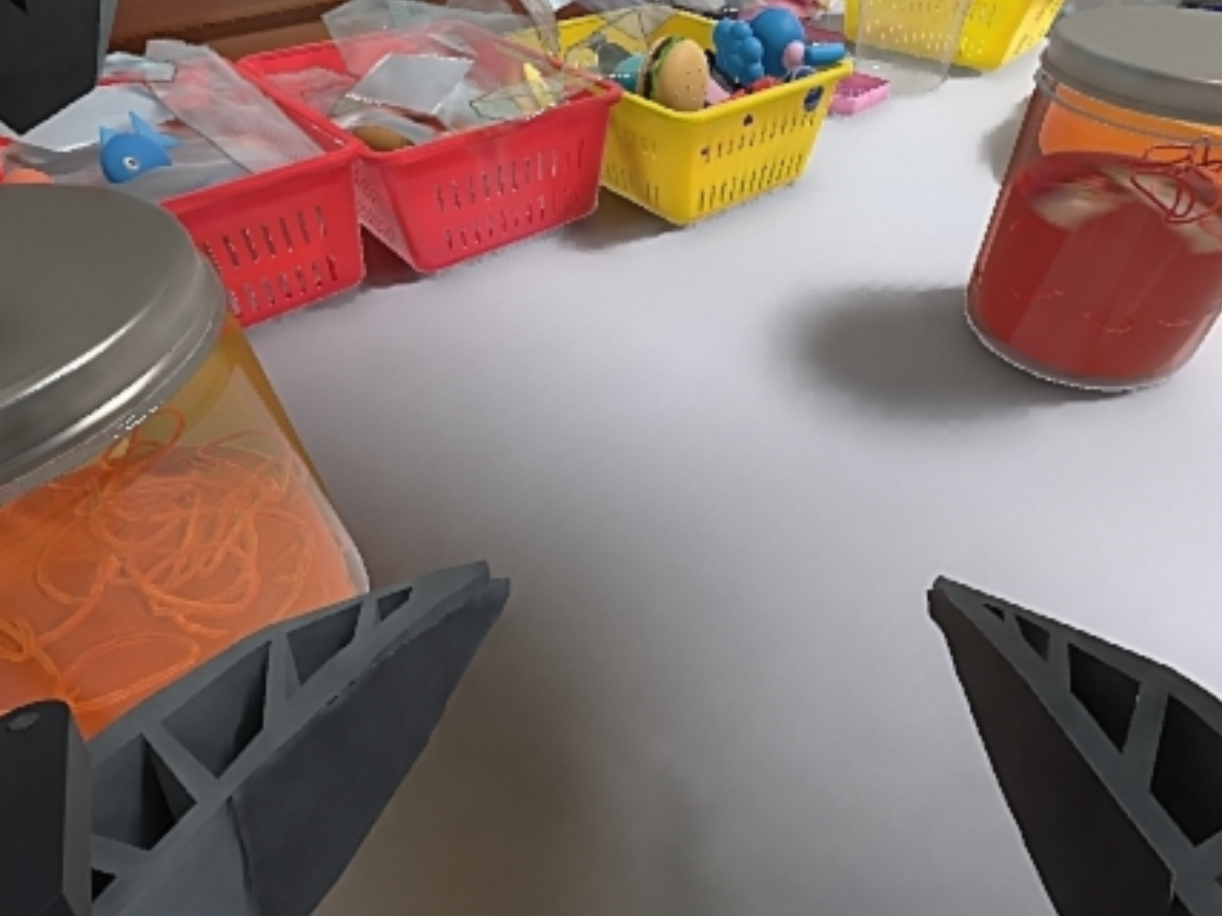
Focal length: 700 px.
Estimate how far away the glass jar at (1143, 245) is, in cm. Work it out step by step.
Actual size ~ 8.6 cm
Edge pixels: (1098, 389), (1183, 123)
Size in pixels = sqrt((1183 - 1098)**2 + (389 - 123)**2) = 279 px
Depth = focal length * actual size / size in pixels = 700 * 8.6 / 279 = 21.6 cm
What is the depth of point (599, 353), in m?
0.26
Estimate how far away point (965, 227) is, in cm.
33.7
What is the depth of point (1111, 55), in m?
0.19
